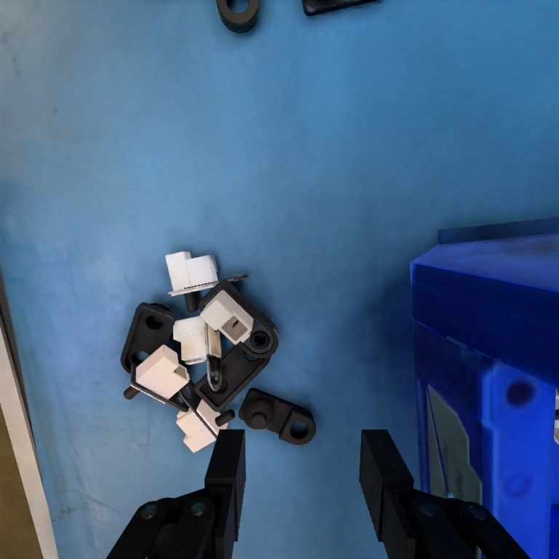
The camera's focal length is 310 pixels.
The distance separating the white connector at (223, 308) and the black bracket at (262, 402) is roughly 71 mm.
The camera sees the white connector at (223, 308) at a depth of 141 mm.
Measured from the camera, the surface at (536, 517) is 92 mm away.
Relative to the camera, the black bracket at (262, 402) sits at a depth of 179 mm.
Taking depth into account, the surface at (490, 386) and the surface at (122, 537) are 93 mm apart.
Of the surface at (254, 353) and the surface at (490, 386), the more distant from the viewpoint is the surface at (254, 353).
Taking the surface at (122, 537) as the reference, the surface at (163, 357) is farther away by 96 mm.
